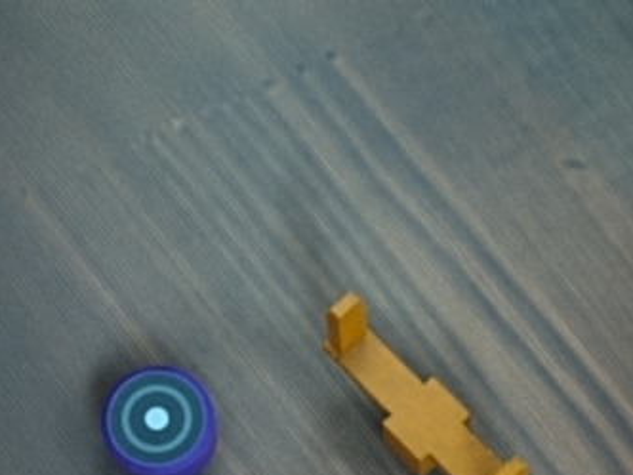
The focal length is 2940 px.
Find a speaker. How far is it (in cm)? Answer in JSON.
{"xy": [145, 411], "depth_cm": 118.5}
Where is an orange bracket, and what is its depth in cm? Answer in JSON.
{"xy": [428, 439], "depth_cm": 117.7}
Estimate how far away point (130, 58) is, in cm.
125.1
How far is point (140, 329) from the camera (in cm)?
122.2
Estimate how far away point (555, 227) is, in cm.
123.0
